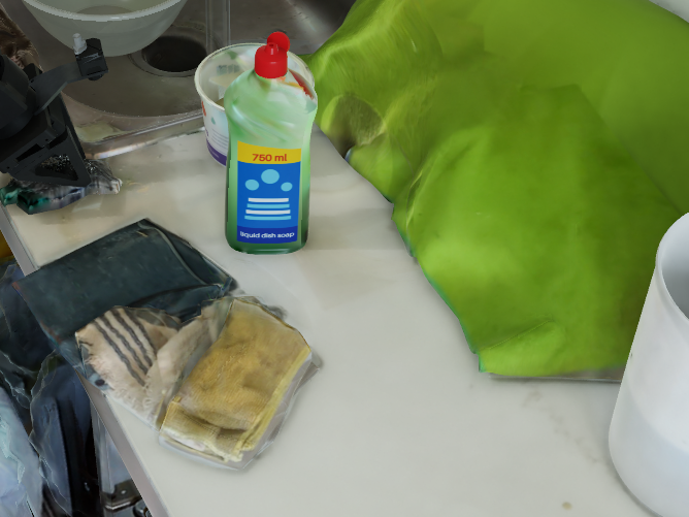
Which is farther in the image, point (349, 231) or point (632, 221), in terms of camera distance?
point (349, 231)

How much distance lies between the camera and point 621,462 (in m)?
1.159

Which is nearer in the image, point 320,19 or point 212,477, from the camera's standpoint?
point 212,477

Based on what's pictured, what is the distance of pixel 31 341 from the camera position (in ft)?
7.391

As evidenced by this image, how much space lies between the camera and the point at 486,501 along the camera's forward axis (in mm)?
1148

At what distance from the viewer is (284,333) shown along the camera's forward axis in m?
1.223

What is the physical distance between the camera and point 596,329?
4.087 feet

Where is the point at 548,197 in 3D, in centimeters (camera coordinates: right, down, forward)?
(18.0, -5.4, 127.3)

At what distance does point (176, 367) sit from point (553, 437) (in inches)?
12.56

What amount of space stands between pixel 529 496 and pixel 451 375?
0.140 meters

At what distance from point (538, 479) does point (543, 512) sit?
0.108ft

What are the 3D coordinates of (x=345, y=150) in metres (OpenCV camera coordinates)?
(0.001, -0.109, 1.446)

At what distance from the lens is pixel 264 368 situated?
3.922 ft

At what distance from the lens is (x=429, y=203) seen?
4.366 feet

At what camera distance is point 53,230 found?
1.349 metres

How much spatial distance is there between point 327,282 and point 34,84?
32.5 cm

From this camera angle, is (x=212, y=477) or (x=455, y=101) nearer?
(x=212, y=477)
